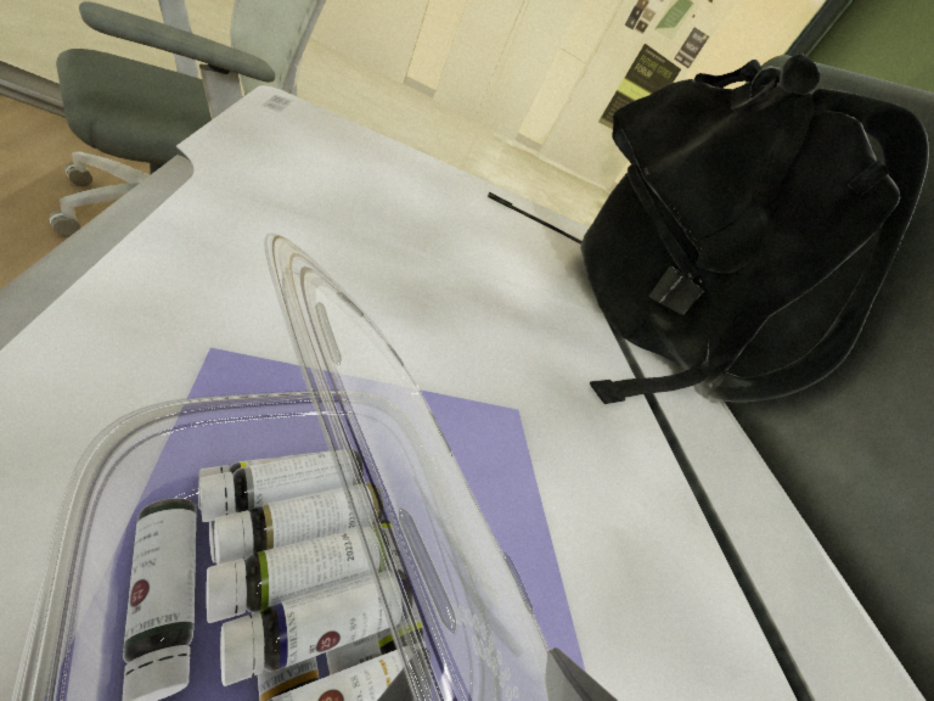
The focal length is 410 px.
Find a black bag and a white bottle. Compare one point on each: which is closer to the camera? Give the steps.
Black bag: pixel (757, 239), depth ~ 46.5 cm
White bottle: pixel (337, 616), depth ~ 17.5 cm
Depths: 17.5 < 46.5
Answer: white bottle
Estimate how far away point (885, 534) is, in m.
0.42
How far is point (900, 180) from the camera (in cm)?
42.0
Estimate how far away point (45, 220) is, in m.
1.20
